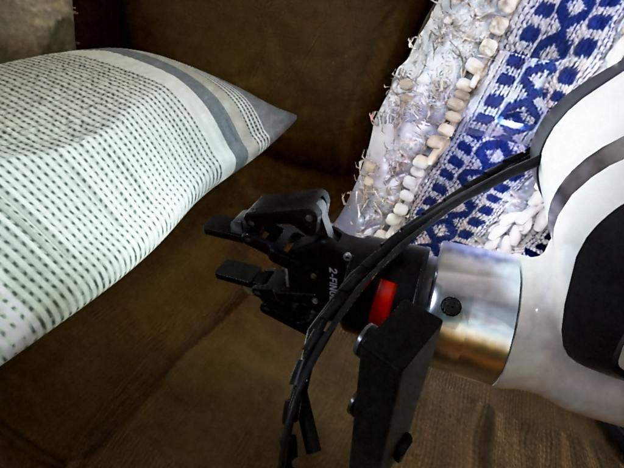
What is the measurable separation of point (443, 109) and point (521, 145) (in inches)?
3.86

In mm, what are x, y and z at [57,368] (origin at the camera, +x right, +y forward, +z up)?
(-224, 309, -118)

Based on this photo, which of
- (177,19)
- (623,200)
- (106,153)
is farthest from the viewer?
(177,19)

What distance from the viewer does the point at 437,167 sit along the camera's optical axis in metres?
0.431

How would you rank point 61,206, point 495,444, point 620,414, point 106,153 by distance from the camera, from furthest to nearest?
point 495,444 > point 106,153 > point 61,206 > point 620,414

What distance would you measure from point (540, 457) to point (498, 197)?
0.897ft

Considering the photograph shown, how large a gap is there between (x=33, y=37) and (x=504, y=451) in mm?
804

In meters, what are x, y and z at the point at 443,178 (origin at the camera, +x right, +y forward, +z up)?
(0.162, 0.432, 0.069)

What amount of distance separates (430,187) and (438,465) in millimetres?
297

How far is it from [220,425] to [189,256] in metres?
0.206

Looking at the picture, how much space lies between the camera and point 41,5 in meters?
0.511

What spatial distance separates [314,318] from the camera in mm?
297

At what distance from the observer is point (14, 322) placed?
0.238 metres

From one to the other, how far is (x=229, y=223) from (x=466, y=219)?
11.87 inches

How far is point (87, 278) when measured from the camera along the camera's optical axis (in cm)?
28.1

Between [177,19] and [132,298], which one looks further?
[177,19]

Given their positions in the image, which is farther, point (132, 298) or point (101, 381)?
point (132, 298)

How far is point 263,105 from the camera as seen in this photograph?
496 mm

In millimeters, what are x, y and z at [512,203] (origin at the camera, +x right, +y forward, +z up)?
(235, 411, 36)

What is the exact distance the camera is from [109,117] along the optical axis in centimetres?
33.5

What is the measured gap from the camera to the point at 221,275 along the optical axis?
310 millimetres

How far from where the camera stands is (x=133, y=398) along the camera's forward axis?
0.312 m

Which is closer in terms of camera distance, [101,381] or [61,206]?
[61,206]
